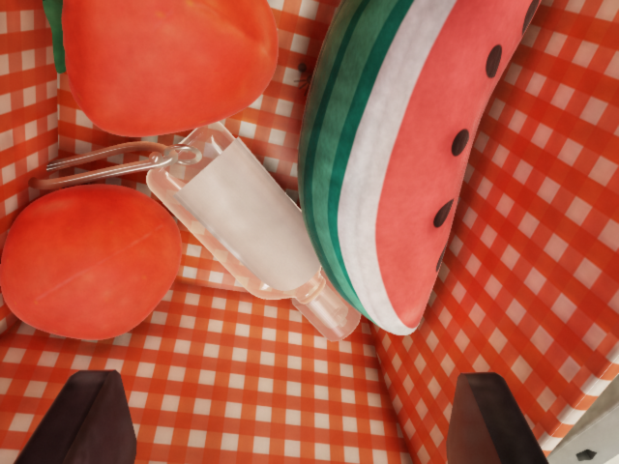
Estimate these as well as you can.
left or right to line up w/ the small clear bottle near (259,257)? Left.
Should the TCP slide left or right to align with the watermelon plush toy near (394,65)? Right.
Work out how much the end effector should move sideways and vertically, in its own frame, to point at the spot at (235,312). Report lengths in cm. Left 2.6cm, down 5.2cm.
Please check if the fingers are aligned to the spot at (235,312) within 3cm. No.
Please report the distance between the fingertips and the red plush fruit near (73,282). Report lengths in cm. ~8.2cm.
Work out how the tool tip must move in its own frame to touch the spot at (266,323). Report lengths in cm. Left 1.4cm, down 5.6cm, forward 8.9cm.
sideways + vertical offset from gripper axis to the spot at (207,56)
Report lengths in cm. Left 2.0cm, up 5.0cm.
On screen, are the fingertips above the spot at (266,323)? No.
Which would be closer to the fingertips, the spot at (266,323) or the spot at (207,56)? The spot at (207,56).
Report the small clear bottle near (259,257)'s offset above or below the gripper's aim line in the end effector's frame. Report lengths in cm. Down 2.0cm.
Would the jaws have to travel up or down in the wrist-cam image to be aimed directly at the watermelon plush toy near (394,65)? Up.
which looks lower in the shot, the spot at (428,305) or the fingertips The fingertips.
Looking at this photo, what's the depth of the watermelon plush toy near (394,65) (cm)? ~10.7cm.
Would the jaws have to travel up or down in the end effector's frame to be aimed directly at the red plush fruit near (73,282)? Down.
